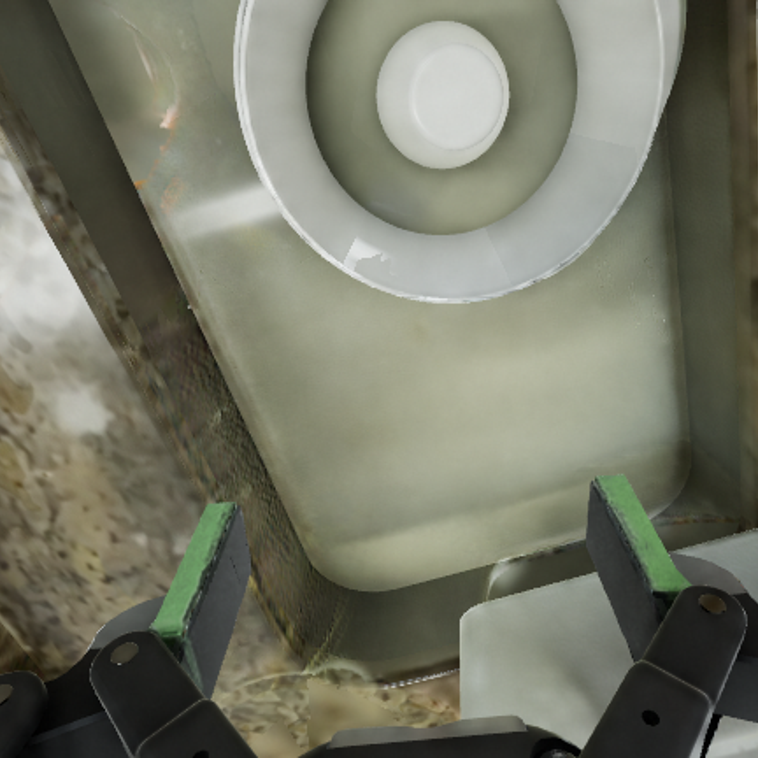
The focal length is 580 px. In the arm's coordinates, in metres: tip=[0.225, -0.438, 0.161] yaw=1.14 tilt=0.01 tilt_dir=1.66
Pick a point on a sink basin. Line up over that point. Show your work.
Sink basin: pixel (71, 144)
Spot straight below the gripper: (403, 282)
Offset right in the picture ≈ -0.147 m
Offset up in the picture ≈ 0.087 m
Picture right, in the arm's axes = (cos(yaw), sin(yaw)) = (cos(1.14), sin(1.14)) = (0.418, 0.909)
Picture up, in the arm's axes = (-sin(yaw), cos(yaw)) = (-0.909, 0.418)
Move = offset right · picture right + offset up · picture up = -0.147 · (0.418, 0.909) + 0.087 · (-0.909, 0.418) = (-0.141, -0.097) m
Target = tip + move = (0.225, -0.438) + (-0.141, -0.097) = (0.084, -0.535) m
Length of the move = √((-0.141)² + (-0.097)²) = 0.171 m
Already lined up (within 0.02 m)? 0.171 ≥ 0.02, so no
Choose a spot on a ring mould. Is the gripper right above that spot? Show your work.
Ring mould: pixel (467, 269)
Spot straight below the gripper: (403, 282)
Offset right in the picture ≈ 0.034 m
Offset up in the picture ≈ 0.015 m
Picture right, in the arm's axes = (cos(yaw), sin(yaw)) = (cos(1.14), sin(1.14)) = (0.418, 0.909)
Picture up, in the arm's axes = (-sin(yaw), cos(yaw)) = (-0.909, 0.418)
Move = offset right · picture right + offset up · picture up = 0.034 · (0.418, 0.909) + 0.015 · (-0.909, 0.418) = (0.001, 0.037) m
Target = tip + move = (0.225, -0.438) + (0.001, 0.037) = (0.226, -0.401) m
Length of the move = √(0.001² + 0.037²) = 0.037 m
Lined up (within 0.02 m)? 0.037 ≥ 0.02, so no
